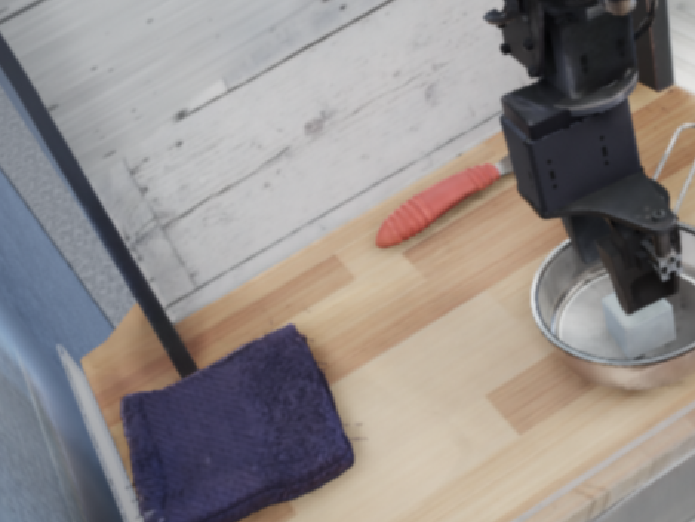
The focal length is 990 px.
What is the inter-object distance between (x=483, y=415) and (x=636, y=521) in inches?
3.99

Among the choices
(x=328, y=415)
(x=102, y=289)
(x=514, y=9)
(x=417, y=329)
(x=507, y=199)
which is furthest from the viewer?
(x=102, y=289)

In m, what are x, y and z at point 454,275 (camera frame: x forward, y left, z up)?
(0.548, -0.059, -0.008)

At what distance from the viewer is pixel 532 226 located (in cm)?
55.7

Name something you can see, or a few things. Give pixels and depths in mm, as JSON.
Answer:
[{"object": "fork", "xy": [461, 183], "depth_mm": 578}]

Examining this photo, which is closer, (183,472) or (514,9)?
(514,9)

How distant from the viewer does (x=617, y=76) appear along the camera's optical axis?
38.0 centimetres

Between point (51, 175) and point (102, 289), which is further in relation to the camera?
point (51, 175)

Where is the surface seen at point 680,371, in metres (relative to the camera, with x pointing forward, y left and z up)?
(0.445, -0.151, -0.050)

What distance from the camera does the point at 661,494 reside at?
493 mm

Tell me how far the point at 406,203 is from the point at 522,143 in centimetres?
19.5

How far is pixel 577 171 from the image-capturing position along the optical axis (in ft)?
1.303

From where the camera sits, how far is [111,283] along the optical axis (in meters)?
1.637

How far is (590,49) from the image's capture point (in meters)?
0.370

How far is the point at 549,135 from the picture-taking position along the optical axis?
15.10 inches

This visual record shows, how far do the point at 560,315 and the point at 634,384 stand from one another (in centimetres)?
6.4

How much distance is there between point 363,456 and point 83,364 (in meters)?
0.203

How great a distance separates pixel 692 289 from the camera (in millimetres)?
488
